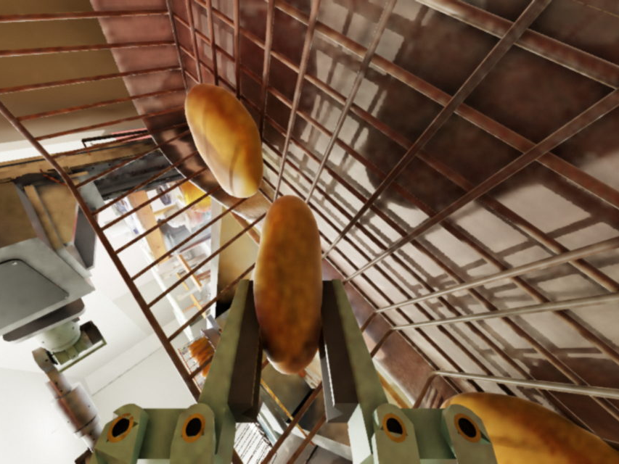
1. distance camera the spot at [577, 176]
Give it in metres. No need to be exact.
0.07 metres.
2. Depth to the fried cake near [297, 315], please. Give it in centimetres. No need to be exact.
The camera is 8 centimetres from the fried cake near [297, 315].
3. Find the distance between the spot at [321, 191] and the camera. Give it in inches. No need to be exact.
Roughly 6 inches from the viewpoint.
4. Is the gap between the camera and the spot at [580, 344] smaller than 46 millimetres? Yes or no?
No.
